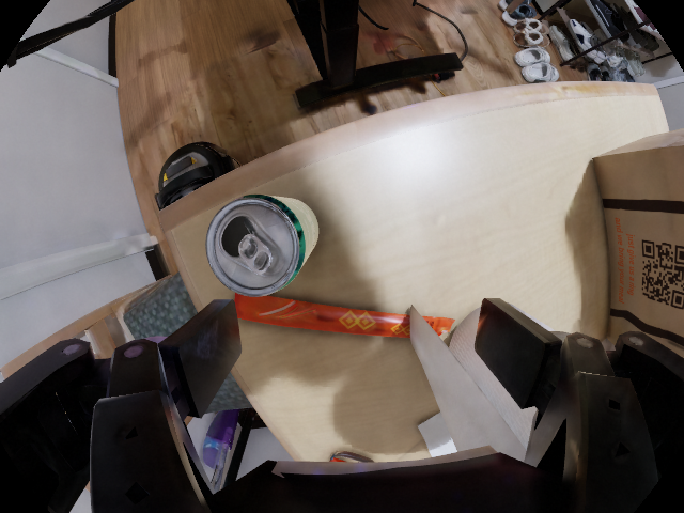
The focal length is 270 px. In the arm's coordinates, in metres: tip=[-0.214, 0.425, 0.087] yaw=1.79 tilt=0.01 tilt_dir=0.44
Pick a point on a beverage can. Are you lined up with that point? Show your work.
Beverage can: pixel (239, 232)
Where the gripper would land: (348, 251)
Offset right in the picture: about -0.082 m
Offset up in the picture: about 0.022 m
Picture right, in the arm's axes = (cos(yaw), sin(yaw)) = (cos(1.79), sin(1.79)) = (-0.217, 0.976)
Picture up, in the arm's axes = (-sin(yaw), cos(yaw)) = (-0.976, -0.217)
Move = offset right * picture right + offset up * picture up = -0.082 * (-0.217, 0.976) + 0.022 * (-0.976, -0.217) = (-0.004, -0.085) m
New position = tip + move = (-0.214, 0.425) + (-0.004, -0.085) = (-0.218, 0.340) m
Length of the move = sqrt((-0.004)^2 + (-0.085)^2) = 0.085 m
Lined up (within 0.02 m)? 0.085 >= 0.02, so no
